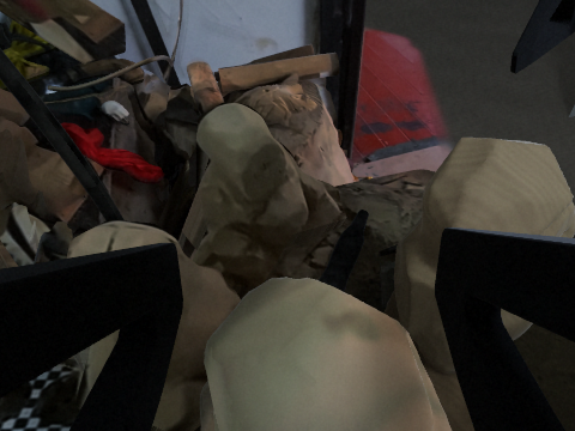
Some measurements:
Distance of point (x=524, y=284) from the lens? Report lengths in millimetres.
~49 millimetres
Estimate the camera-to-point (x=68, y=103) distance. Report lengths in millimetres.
~682 millimetres
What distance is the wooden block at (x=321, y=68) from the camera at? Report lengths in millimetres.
~784 millimetres
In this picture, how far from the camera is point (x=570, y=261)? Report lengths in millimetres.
~41 millimetres
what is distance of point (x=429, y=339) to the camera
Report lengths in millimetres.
~234 millimetres
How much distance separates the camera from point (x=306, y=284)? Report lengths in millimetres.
~103 millimetres
